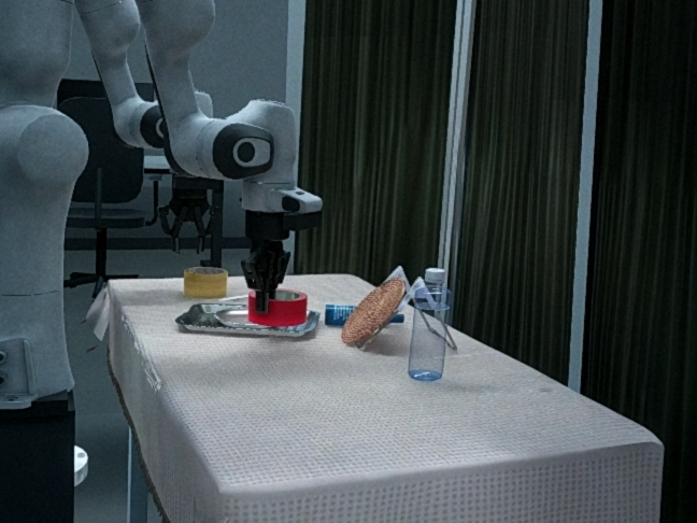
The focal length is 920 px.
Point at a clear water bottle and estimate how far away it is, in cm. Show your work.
Pixel: (423, 356)
Edge pixels: (424, 381), (434, 284)
Size in pixels = sqrt((434 - 424)**2 + (381 - 284)**2) = 98 px
Physical size ~ 15.1 cm
Depth = focal length * physical size / size in pixels = 920 * 15.1 / 98 = 141.8 cm
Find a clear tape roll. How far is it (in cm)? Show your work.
Pixel: (194, 287)
Edge pixels: (184, 283), (226, 283)
Size in pixels = 226 - 184 = 42 px
Physical size ~ 9.0 cm
Depth = focal length * physical size / size in pixels = 920 * 9.0 / 42 = 197.1 cm
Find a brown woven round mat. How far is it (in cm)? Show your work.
Pixel: (370, 316)
Edge pixels: (343, 341), (404, 280)
Size in pixels = sqrt((404 - 343)**2 + (341 - 280)**2) = 86 px
Physical size ~ 15.5 cm
Depth = focal length * physical size / size in pixels = 920 * 15.5 / 86 = 165.8 cm
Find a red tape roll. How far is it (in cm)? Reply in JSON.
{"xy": [293, 305], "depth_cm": 154.8}
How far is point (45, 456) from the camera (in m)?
1.228
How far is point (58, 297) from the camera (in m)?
1.250
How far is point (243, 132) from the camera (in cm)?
141.9
